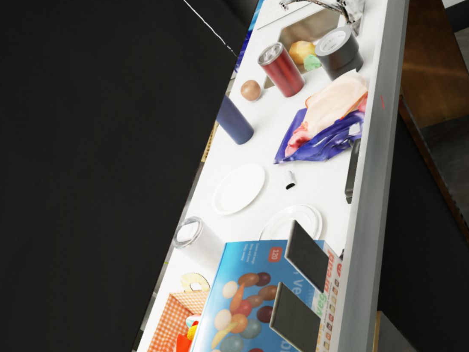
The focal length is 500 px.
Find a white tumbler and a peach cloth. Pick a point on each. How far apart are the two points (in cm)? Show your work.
White tumbler: pixel (205, 256), depth: about 114.5 cm
Peach cloth: pixel (332, 110), depth: about 125.6 cm
Difference in the image plane: about 47.9 cm
Depth difference = 125.6 - 114.5 = 11.1 cm
Distance = sqrt(difference in the image plane^2 + depth difference^2) = sqrt(47.9^2 + 11.1^2) = 49.2 cm
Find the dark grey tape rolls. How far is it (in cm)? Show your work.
Pixel: (339, 50)
Edge pixels: (318, 59), (355, 37)
Apparent size = sqrt((355 - 318)^2 + (59 - 37)^2) = 43 px
True size: about 11.1 cm
Depth = focal length * true size / apparent size = 500 * 11.1 / 43 = 129.1 cm
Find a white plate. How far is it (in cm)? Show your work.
Pixel: (247, 188)
Edge pixels: (215, 212), (261, 166)
Apparent size = sqrt((261 - 215)^2 + (212 - 166)^2) = 65 px
True size: about 18.0 cm
Depth = focal length * true size / apparent size = 500 * 18.0 / 65 = 138.5 cm
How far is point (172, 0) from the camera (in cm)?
59.8
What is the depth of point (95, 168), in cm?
47.0
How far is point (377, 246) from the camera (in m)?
1.021
